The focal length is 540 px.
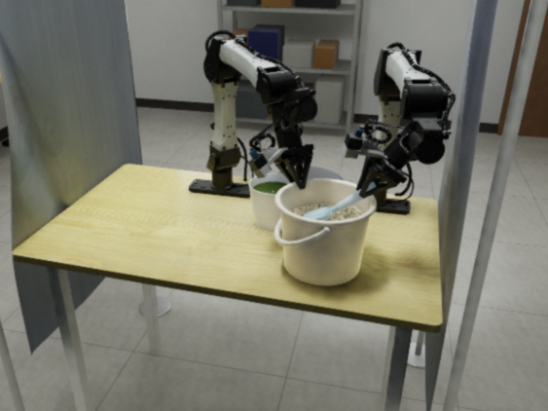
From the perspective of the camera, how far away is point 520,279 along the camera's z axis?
255.3 cm

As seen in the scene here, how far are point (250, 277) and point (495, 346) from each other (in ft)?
4.41

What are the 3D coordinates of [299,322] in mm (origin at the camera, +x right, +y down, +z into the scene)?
(105, 488, 2244)

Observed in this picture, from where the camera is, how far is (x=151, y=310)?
199.1cm

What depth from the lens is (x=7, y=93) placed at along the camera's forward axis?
1.20 m

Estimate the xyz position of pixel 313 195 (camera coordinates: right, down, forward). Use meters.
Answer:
(0.097, -0.025, 1.315)

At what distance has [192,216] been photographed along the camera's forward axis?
1.50 m

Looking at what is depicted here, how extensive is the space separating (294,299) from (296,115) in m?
0.40

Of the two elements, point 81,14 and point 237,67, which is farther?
point 81,14

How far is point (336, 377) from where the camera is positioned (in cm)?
197.4

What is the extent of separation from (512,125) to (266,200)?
2.238ft

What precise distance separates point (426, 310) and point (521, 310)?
1.43m

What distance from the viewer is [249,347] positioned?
2.11 m

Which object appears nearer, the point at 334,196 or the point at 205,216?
the point at 334,196

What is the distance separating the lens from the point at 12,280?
8.143 ft

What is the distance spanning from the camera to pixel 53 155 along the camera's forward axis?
1.44 m

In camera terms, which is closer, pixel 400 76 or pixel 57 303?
pixel 400 76
